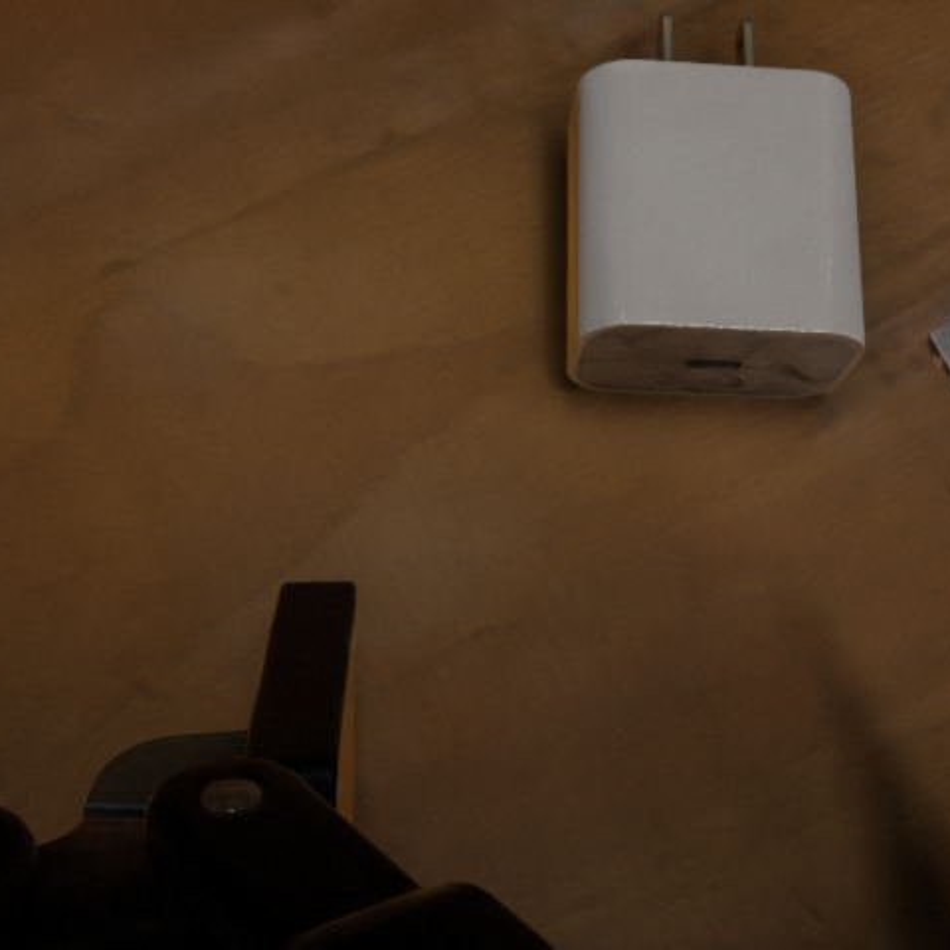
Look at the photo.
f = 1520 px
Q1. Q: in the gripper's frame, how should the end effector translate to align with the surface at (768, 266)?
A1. 21 millimetres to the right, 28 millimetres up

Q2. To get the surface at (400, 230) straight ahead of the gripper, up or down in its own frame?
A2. up

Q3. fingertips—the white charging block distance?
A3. 73 millimetres

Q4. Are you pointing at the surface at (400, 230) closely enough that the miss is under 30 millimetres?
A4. nope

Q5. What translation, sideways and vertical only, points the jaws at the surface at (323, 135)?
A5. 42 millimetres to the left, 41 millimetres up

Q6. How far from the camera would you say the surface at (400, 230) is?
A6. 238 millimetres

